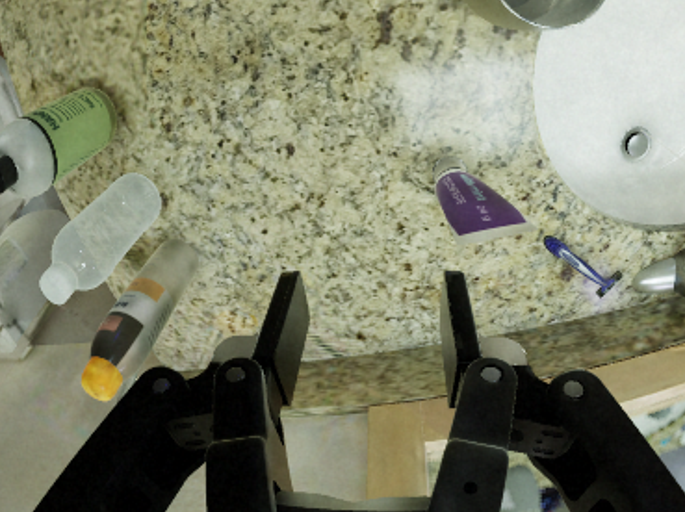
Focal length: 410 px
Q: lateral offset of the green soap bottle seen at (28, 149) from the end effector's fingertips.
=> left by 268 mm
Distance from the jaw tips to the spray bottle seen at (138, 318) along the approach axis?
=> 114 mm
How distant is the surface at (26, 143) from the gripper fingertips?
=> 294 mm
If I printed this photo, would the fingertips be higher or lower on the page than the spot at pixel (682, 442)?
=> higher
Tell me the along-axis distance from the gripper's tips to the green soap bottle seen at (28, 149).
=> 112 mm
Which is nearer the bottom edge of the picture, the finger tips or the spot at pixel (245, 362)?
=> the spot at pixel (245, 362)
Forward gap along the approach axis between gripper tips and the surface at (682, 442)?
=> 52 mm
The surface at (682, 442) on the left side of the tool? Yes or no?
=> no
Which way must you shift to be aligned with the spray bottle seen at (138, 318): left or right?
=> left
